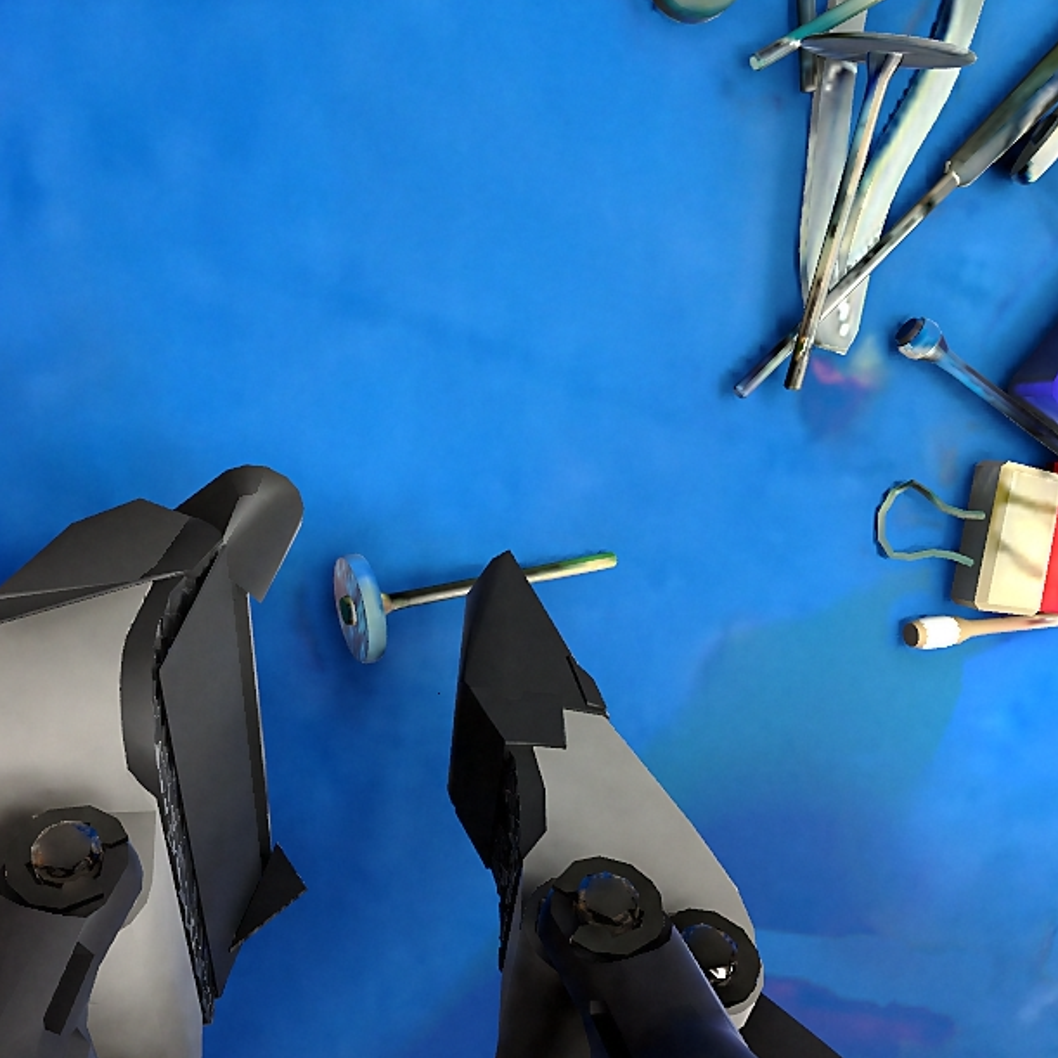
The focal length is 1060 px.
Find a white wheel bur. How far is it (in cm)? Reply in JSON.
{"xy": [1038, 158], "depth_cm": 14.2}
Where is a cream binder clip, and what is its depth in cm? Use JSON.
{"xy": [996, 539], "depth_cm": 15.6}
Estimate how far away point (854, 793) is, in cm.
16.9
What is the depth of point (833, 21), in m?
0.140
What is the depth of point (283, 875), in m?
0.129
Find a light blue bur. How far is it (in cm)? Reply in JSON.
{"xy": [359, 599], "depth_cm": 13.7}
